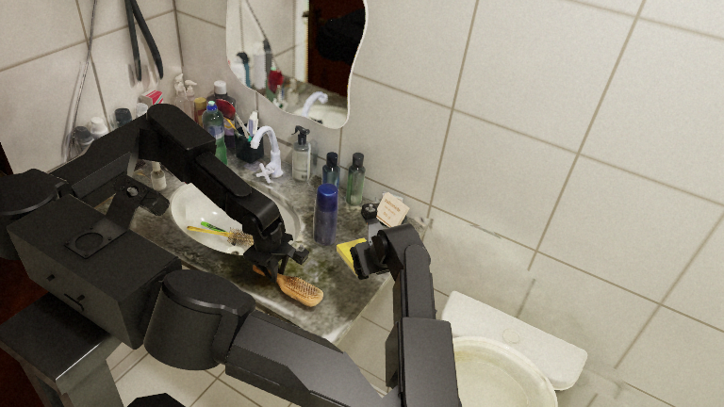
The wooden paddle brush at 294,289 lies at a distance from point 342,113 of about 485 mm.
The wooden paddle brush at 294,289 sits 1170 mm from the camera.
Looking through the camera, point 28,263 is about 850 mm away.
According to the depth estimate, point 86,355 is 793 mm from the camera.
